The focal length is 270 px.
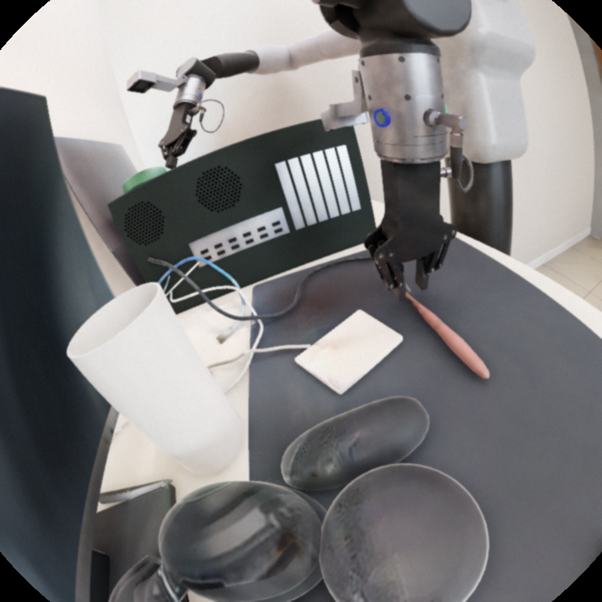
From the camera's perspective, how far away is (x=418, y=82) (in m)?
0.114

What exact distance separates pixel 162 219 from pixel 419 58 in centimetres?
38.1

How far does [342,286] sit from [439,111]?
24.9 cm

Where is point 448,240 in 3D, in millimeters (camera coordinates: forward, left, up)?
(226, -140, 58)

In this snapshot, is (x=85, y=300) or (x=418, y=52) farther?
(x=85, y=300)

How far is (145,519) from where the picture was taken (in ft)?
0.448

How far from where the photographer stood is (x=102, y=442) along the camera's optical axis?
148 millimetres

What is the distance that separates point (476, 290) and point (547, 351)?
0.114m

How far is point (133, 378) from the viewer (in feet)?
0.396

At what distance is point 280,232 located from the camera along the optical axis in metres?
0.414

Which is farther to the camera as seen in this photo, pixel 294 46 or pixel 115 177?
pixel 294 46

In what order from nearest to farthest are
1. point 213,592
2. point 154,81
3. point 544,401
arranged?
point 213,592 < point 544,401 < point 154,81

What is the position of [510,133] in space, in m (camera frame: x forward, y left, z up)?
(0.261, -0.313, 0.250)

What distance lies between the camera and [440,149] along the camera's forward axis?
14.7 centimetres

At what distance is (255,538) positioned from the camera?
0.302 ft

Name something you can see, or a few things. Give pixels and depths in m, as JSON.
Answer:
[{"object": "black cable", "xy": [299, 289], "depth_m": 0.367}, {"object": "white cup", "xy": [175, 417], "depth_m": 0.143}, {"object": "white rectangular slab", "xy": [337, 361], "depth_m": 0.236}]

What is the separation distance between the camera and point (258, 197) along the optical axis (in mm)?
381

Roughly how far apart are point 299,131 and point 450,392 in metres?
0.380
